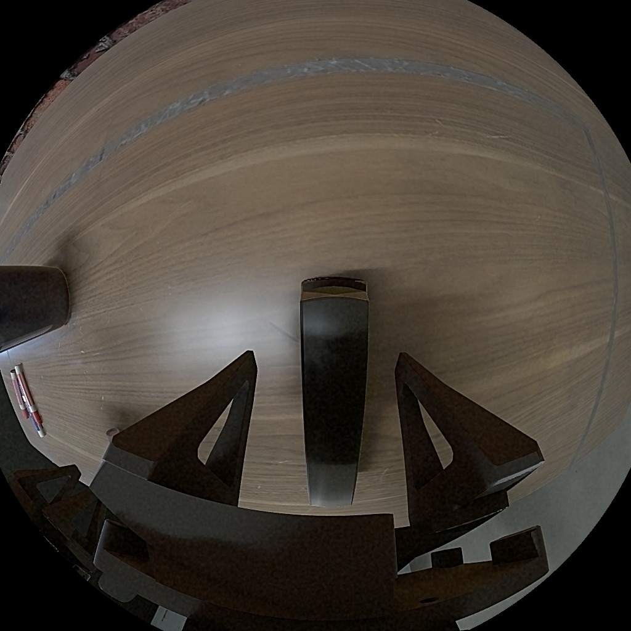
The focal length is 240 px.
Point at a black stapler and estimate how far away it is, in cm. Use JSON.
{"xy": [334, 347], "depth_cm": 9.7}
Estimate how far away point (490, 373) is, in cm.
14.6
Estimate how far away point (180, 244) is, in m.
0.143
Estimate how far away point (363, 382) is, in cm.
10.0
